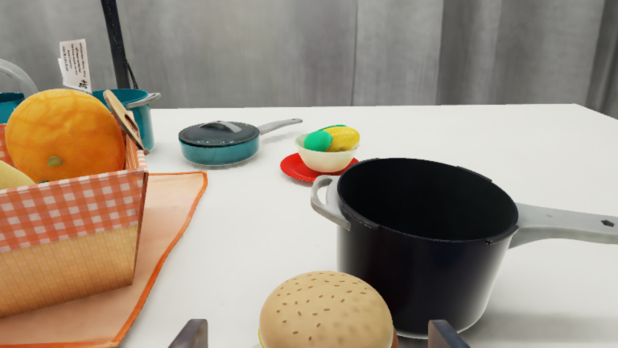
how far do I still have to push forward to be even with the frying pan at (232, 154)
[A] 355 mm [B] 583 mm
A
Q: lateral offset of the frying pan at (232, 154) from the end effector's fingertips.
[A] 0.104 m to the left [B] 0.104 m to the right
A
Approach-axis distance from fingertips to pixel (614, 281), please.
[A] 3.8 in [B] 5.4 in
B
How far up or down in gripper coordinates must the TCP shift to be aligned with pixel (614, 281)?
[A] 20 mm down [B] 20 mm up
A
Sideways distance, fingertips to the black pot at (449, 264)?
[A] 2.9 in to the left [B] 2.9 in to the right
B
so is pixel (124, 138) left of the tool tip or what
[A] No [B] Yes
B
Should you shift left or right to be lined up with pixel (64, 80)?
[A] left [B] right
A
